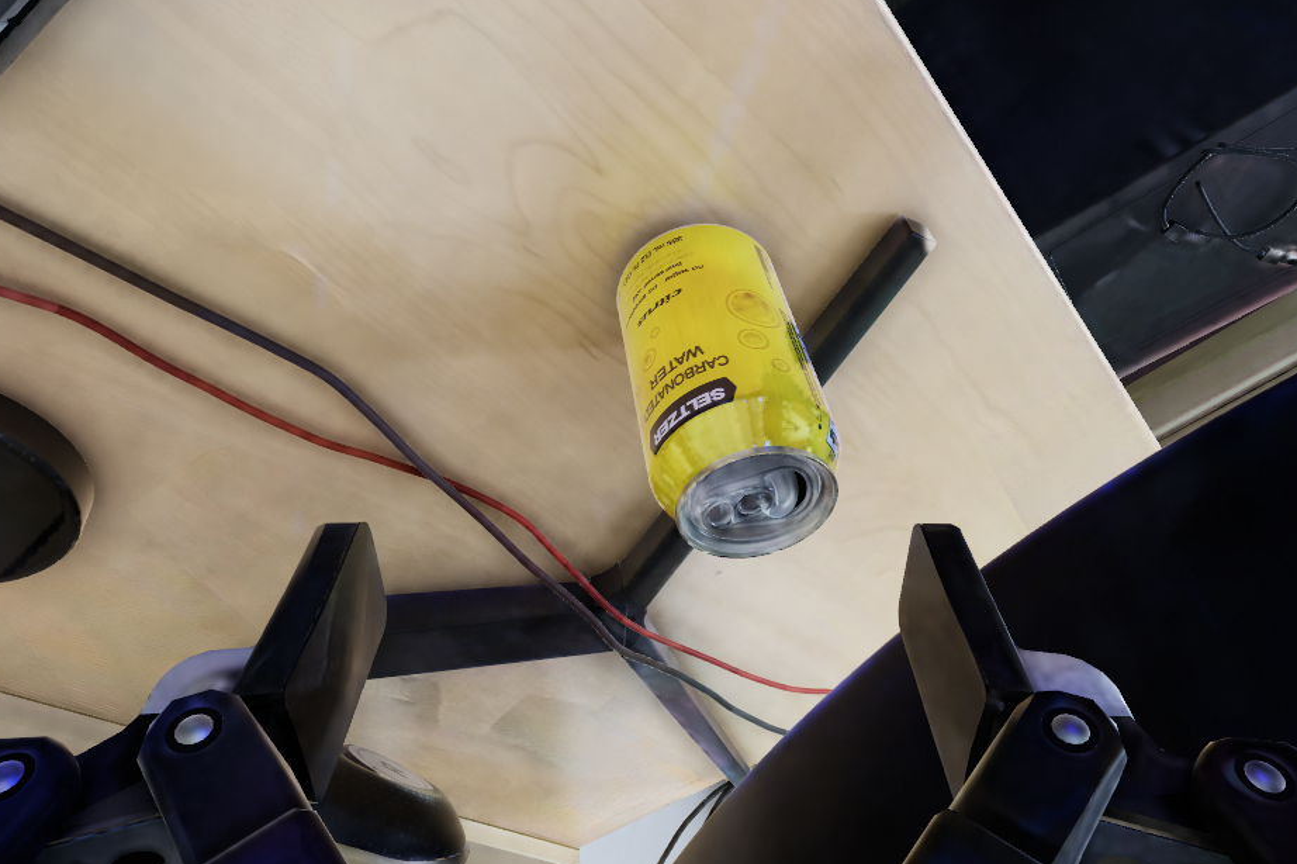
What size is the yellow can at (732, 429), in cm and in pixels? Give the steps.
Actual span ≈ 12.7 cm
Edge pixels: (656, 237), (780, 549)
Span in the image = sqrt((780 - 656)^2 + (549 - 237)^2) = 336 px
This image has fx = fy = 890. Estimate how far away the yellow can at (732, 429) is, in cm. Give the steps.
Distance = focal length * actual span / span in the image = 890 * 12.7 / 336 = 33.6 cm
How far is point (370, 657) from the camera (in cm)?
14.2
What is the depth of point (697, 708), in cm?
60.9
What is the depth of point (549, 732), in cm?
64.3
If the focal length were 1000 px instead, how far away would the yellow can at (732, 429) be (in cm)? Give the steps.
Distance = focal length * actual span / span in the image = 1000 * 12.7 / 336 = 37.8 cm
